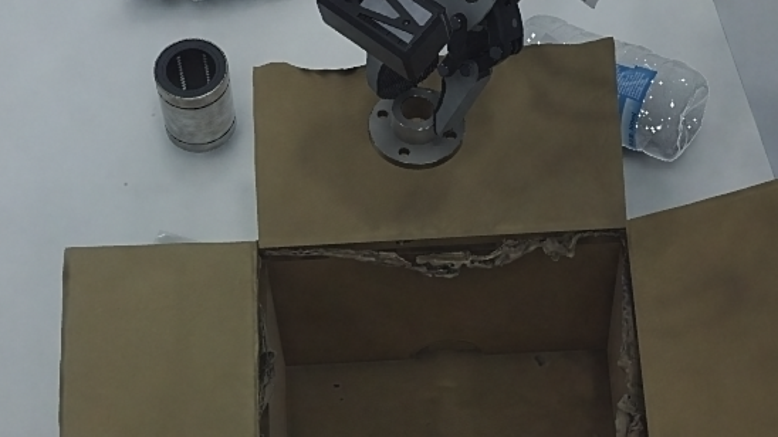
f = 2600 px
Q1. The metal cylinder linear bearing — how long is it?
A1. roughly 0.09 m

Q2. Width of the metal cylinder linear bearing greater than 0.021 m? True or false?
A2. true

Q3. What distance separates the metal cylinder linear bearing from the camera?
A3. roughly 1.82 m

